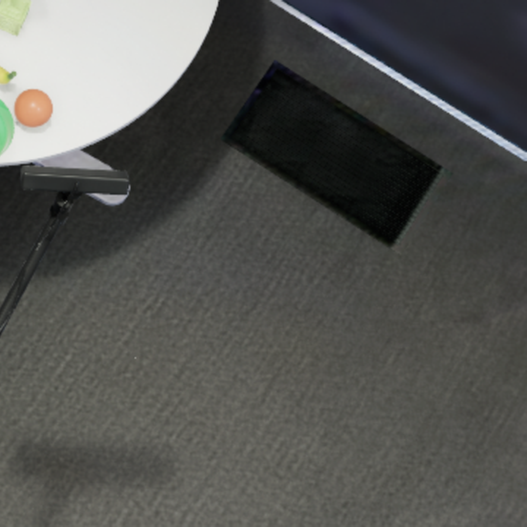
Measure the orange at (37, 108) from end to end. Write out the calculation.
Physical size ~ 7.1 cm
Opposite edges: (13, 108), (52, 108)
Size in pixels = 52 - 13 = 39 px
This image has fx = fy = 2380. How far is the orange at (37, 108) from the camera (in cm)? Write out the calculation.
Depth = focal length * physical size / size in pixels = 2380 * 7.1 / 39 = 433.3 cm
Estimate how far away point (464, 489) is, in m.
5.07
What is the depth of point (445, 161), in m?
5.34
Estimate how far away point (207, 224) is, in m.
5.20
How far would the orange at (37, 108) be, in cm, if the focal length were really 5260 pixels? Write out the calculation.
Depth = focal length * physical size / size in pixels = 5260 * 7.1 / 39 = 957.6 cm
